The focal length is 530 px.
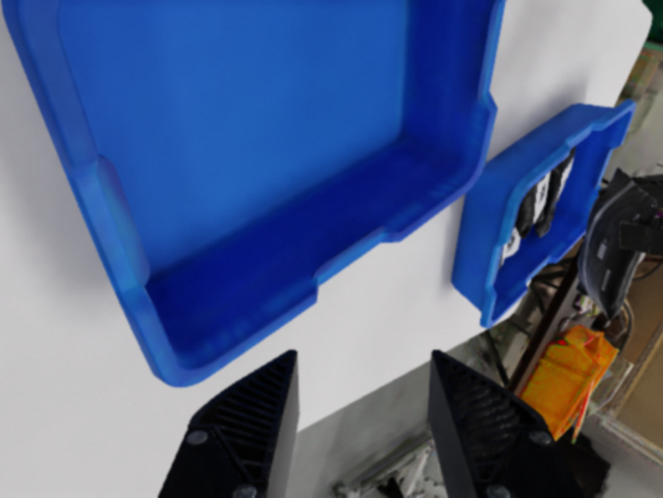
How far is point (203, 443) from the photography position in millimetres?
134

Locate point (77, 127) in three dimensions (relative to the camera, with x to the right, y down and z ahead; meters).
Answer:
(-0.094, -0.045, 0.198)

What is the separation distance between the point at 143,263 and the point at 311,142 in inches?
7.26

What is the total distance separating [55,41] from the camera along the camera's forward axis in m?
0.180

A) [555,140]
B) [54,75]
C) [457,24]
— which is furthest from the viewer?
[555,140]

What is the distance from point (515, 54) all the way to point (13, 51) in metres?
0.493

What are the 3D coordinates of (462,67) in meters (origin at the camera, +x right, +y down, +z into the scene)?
(0.103, -0.142, 0.413)

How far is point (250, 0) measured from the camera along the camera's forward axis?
1.021 feet

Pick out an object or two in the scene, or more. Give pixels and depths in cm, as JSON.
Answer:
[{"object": "orange bin", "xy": [576, 379], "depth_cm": 151.6}]

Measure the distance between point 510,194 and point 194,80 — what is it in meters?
0.388

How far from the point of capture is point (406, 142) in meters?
0.477

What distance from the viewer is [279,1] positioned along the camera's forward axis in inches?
12.81

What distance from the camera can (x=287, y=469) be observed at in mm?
156

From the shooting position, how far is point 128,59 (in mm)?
277

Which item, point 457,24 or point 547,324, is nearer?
point 457,24

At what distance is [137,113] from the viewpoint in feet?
0.968

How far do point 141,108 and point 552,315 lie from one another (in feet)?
4.598

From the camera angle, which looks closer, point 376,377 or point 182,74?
point 182,74
